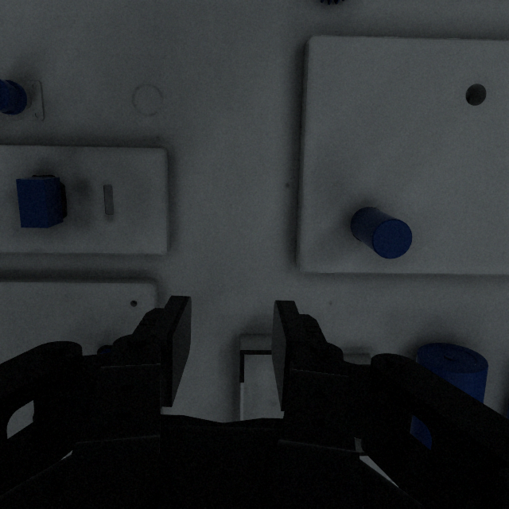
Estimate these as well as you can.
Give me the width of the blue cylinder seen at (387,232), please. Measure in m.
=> Roughly 0.017 meters.
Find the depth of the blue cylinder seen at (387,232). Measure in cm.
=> Somewhere near 16.9 centimeters.
